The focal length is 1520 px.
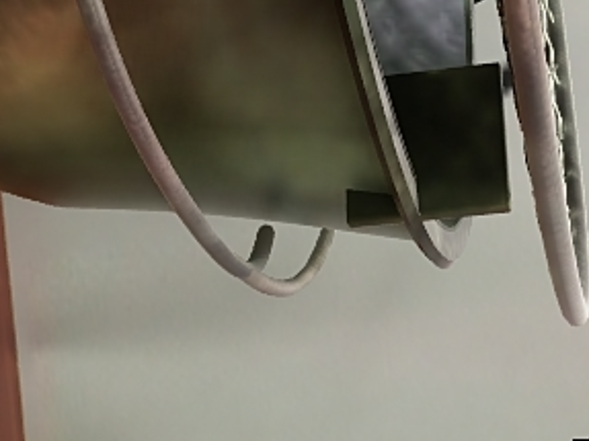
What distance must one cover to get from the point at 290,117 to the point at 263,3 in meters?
0.023

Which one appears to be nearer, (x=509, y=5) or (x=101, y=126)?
(x=509, y=5)

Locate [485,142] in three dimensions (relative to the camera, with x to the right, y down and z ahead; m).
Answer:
(0.029, -0.012, 0.232)

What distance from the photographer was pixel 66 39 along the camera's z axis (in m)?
0.218

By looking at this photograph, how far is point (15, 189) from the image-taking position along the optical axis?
0.265 m

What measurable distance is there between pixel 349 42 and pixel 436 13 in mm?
173

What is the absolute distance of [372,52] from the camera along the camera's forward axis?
20.2 centimetres

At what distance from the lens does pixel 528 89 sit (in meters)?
0.182

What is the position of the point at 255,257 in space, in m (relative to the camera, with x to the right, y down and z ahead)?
(-0.006, 0.006, 0.251)

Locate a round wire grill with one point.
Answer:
[536, 103]

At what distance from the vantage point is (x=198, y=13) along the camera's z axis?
8.12 inches

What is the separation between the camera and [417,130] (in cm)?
23.6

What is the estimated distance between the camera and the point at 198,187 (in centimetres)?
25.0

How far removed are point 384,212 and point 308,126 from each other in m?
0.021

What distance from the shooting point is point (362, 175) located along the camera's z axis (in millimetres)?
228

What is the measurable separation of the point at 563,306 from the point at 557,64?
0.146m

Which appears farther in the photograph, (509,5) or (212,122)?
(212,122)

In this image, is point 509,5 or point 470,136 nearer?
point 509,5
